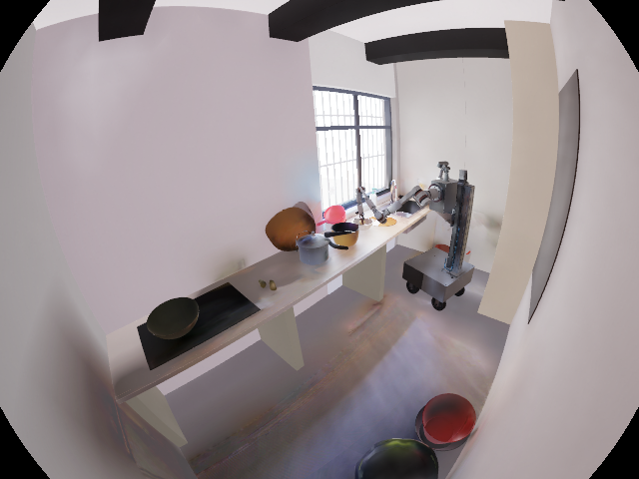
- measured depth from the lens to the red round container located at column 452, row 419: 119 centimeters
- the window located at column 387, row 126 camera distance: 286 centimeters
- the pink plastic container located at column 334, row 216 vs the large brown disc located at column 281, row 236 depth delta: 45 centimeters
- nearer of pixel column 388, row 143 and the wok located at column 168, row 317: The wok located at column 168, row 317
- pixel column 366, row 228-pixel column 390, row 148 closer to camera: Pixel column 366, row 228
